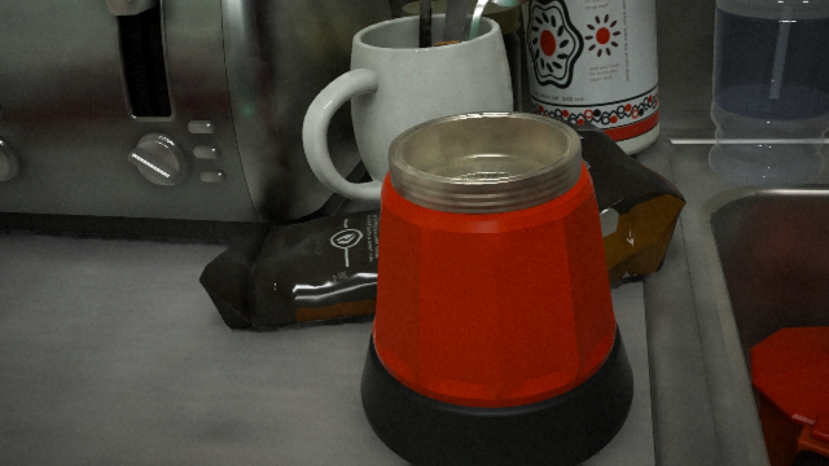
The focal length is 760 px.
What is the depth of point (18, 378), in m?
0.37
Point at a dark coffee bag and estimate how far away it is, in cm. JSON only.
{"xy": [266, 291], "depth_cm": 37.7}
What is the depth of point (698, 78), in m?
0.59
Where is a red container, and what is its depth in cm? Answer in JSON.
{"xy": [500, 259], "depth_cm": 25.4}
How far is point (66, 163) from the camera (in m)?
0.46
